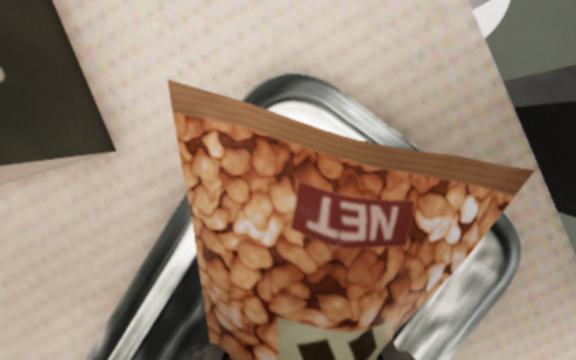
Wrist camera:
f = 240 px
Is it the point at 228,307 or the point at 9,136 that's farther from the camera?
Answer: point at 9,136
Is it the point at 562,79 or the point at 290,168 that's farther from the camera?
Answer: point at 562,79
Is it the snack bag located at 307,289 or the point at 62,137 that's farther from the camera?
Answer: point at 62,137
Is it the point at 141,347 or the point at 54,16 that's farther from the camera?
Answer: point at 141,347
